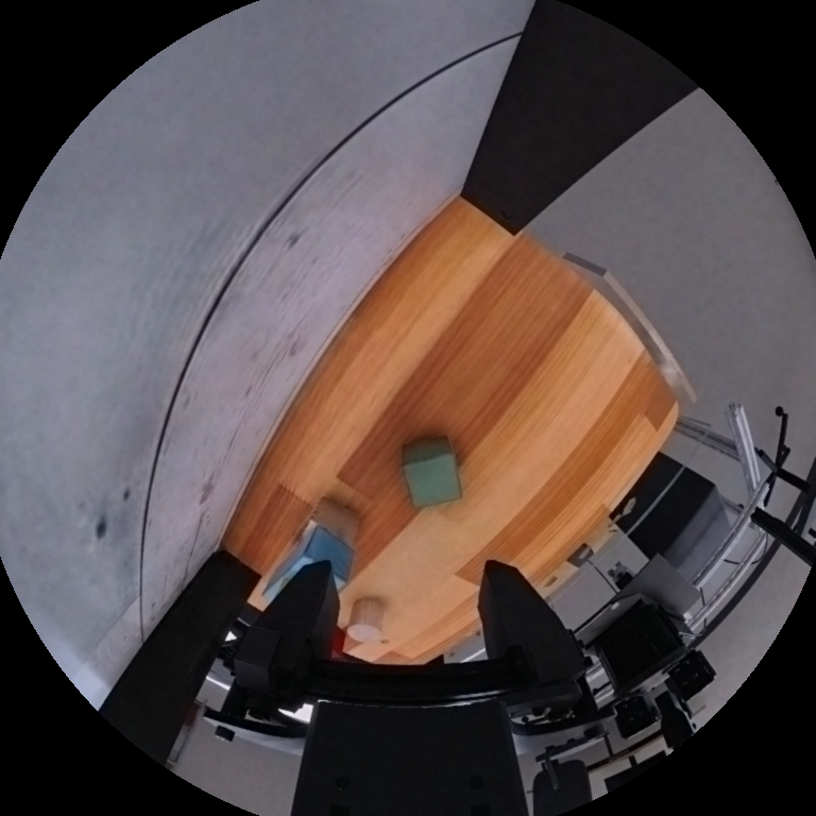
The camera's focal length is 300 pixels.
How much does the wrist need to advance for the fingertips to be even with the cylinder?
Along where the gripper points, the separation between its tips and the cylinder is 8.2cm.
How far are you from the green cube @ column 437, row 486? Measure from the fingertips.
The green cube @ column 437, row 486 is located 6.8cm from the end effector's fingertips.
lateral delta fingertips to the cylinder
To be in line with the cylinder, the fingertips should slide 3.7cm to the left.
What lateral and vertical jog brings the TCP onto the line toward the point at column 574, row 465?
To face the point at column 574, row 465 head-on, the hand should translate 11.7cm to the right and 0.1cm up.
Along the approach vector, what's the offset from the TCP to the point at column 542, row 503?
Measured along the approach axis, the fingertips are short of the point at column 542, row 503 by 9.5cm.
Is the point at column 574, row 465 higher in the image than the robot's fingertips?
Yes.
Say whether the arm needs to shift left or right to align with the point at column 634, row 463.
To center on the point at column 634, row 463, the arm must translate right.
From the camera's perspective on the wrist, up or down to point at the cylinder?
As shown by the wrist cam, the gripper reaches the cylinder in aim by moving down.
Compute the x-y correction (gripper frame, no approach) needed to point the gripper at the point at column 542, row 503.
In the gripper frame, pointing the fingers straight at the point at column 542, row 503 calls for a shift of 9.7cm to the right and 2.8cm down.
